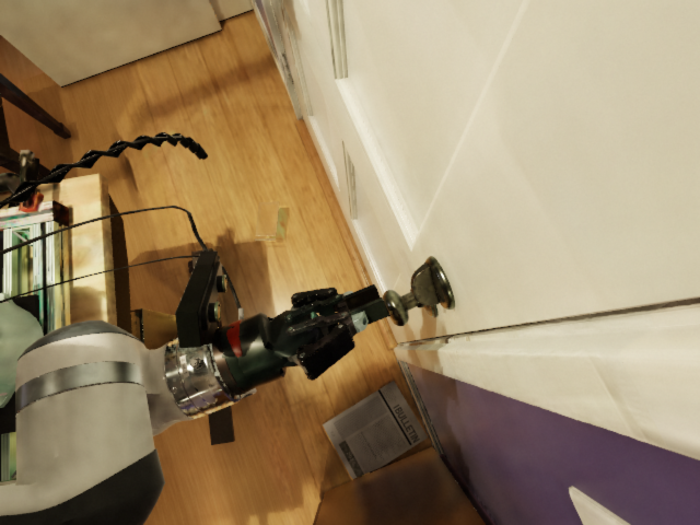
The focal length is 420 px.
Pixel x=3, y=282 appears at a camera distance of 29 inches.
The newspaper near x=394, y=428 is at a depth of 55 inches.
Between pixel x=146, y=313 and pixel x=573, y=76, the one closer to the camera is pixel x=573, y=76.
Of pixel x=376, y=42 and pixel x=60, y=118, nearest the camera position is pixel x=376, y=42.
